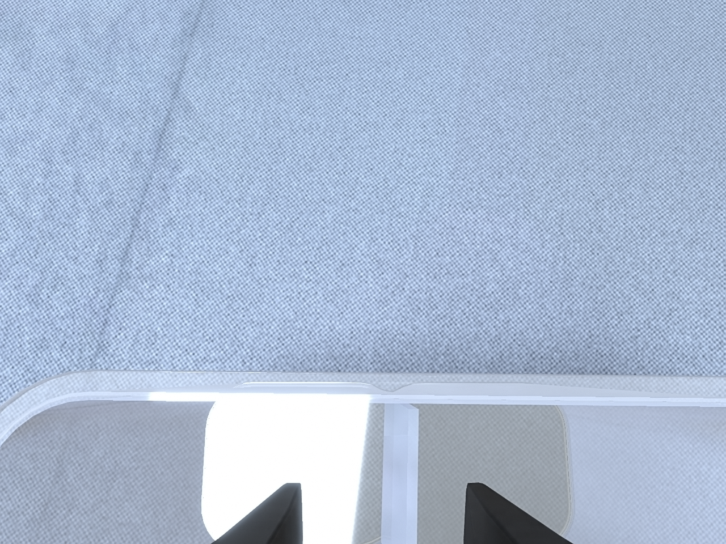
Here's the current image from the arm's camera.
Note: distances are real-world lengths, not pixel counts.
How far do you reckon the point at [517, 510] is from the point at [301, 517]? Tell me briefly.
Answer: Best guess: 39 mm.
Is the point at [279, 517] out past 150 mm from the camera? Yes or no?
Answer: No.
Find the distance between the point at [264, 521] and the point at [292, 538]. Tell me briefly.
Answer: About 12 mm apart.
